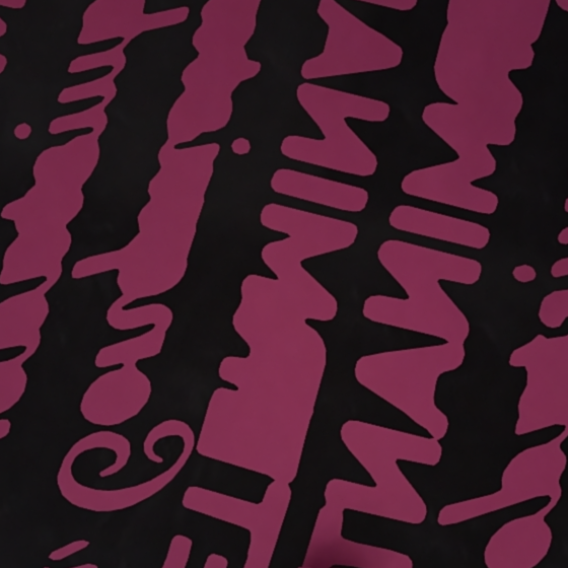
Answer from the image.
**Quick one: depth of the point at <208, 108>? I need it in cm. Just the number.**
14.3

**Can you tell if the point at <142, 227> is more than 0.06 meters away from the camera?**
yes

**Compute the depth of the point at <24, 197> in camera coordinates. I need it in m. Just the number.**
0.140

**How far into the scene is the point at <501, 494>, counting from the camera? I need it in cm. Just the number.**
12.6

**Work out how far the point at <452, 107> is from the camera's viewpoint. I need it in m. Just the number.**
0.143

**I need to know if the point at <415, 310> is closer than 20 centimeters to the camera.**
yes

